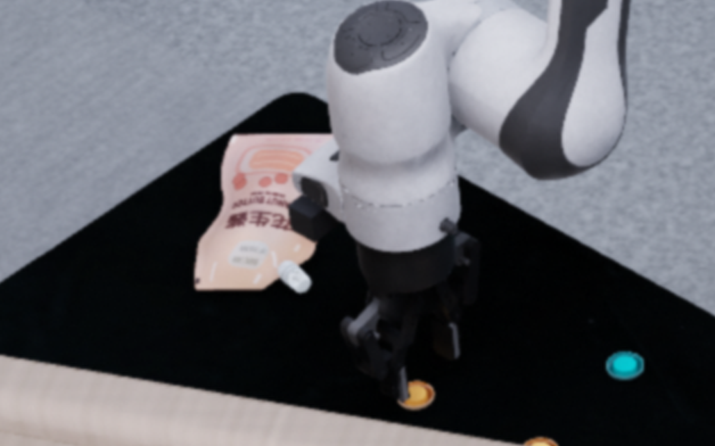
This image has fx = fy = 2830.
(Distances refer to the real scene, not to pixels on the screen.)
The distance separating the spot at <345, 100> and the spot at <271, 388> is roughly 0.35 meters.
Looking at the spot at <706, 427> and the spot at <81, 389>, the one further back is the spot at <706, 427>.
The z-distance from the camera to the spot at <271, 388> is 2.28 meters.
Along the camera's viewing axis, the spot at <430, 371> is 2.27 meters out.
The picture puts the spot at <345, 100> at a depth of 2.01 meters.
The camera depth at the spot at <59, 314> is 2.37 meters.
